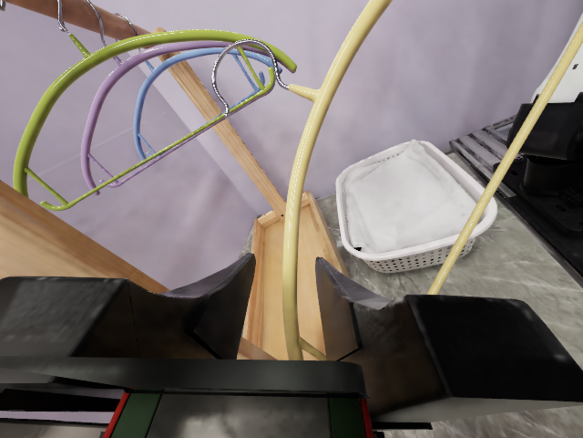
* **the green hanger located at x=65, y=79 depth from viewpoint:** 224 mm
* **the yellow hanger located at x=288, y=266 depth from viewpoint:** 136 mm
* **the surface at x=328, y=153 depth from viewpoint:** 646 mm
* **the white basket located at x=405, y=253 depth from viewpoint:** 309 mm
